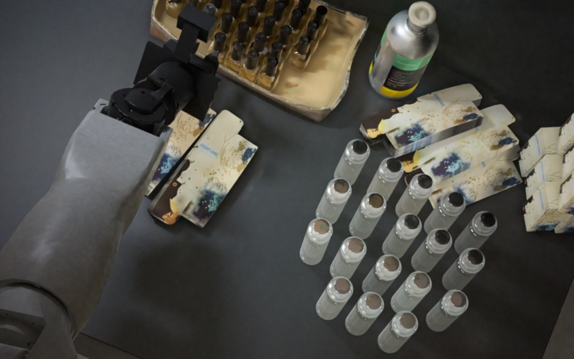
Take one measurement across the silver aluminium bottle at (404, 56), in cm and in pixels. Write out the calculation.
Actual span ~ 6.9 cm
Endpoints: (378, 44), (426, 66)
Span in pixels = sqrt((426 - 378)**2 + (66 - 44)**2) = 53 px
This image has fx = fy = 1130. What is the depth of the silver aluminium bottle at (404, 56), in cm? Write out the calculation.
Distance = focal length * actual span / span in pixels = 1130 * 6.9 / 53 = 147.1 cm
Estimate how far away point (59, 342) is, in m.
1.003
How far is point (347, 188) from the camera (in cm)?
140.0
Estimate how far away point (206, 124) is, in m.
1.498
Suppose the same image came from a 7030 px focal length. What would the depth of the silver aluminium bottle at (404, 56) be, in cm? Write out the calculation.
Distance = focal length * actual span / span in pixels = 7030 * 6.9 / 53 = 915.2 cm
